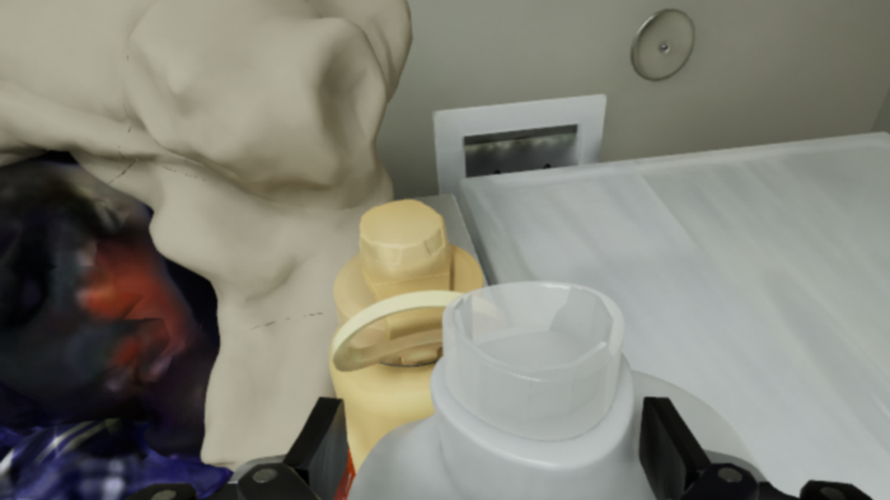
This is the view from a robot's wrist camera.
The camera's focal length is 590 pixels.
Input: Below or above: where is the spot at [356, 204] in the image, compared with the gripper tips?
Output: In the image, the spot at [356, 204] is above the gripper tips.
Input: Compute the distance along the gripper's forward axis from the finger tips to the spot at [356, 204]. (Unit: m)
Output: 0.164m ahead.
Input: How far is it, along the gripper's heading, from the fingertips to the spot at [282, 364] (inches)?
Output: 5.4in in the pointing direction.
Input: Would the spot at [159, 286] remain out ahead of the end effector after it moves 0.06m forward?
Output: Yes
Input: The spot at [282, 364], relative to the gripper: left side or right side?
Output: Left.
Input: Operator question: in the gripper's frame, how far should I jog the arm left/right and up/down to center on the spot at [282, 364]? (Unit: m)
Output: The gripper should go 0.117m left and 0.047m down.
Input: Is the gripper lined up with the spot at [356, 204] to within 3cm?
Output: No
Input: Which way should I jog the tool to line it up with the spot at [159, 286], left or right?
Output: For the spot at [159, 286], it's left.
